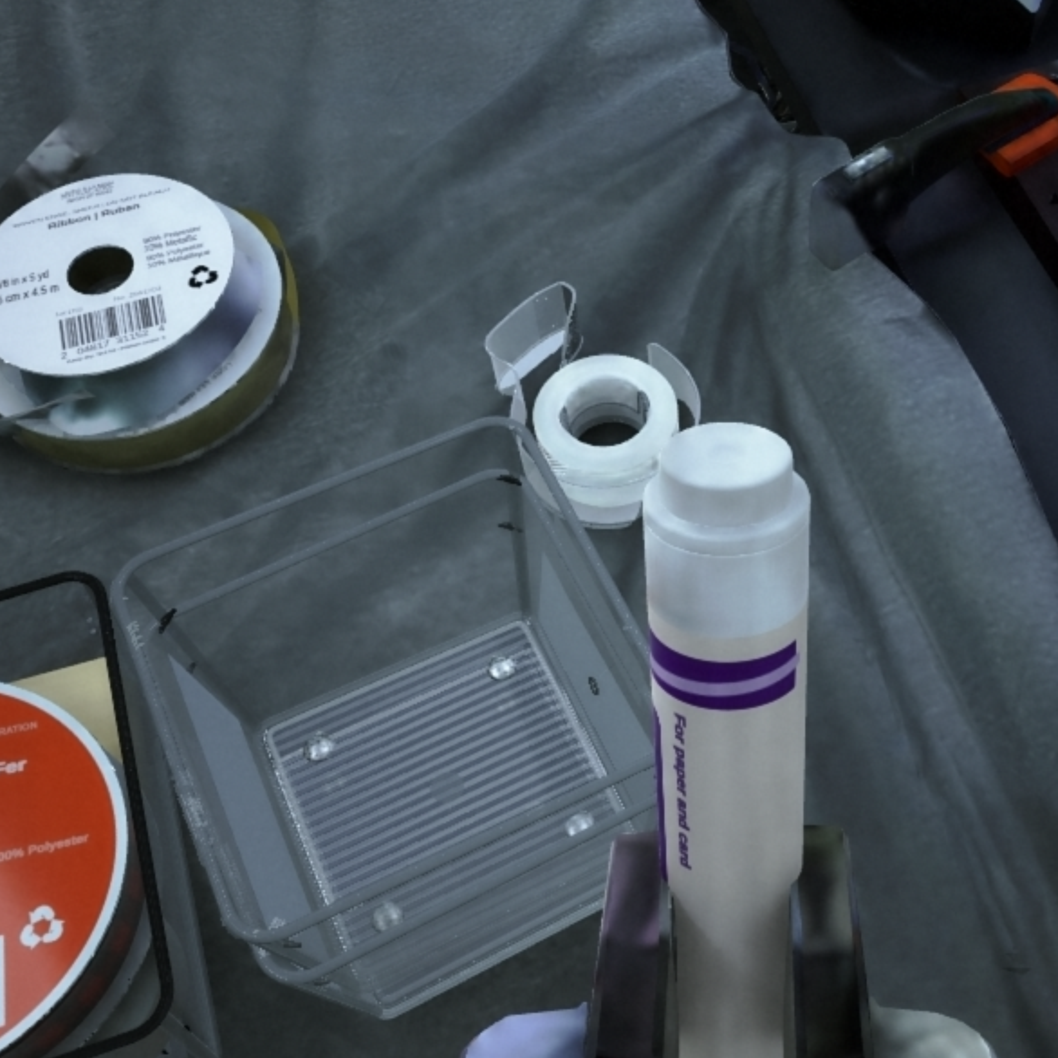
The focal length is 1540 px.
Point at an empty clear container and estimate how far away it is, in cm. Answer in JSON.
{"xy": [436, 661], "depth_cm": 41.4}
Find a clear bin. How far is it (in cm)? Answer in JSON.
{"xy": [562, 872], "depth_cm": 34.9}
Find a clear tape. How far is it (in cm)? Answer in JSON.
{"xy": [544, 329], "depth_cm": 49.9}
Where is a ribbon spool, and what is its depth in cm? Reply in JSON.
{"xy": [105, 369], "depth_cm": 45.1}
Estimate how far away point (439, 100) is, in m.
0.57
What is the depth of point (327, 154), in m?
0.55
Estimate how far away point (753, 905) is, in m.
0.16
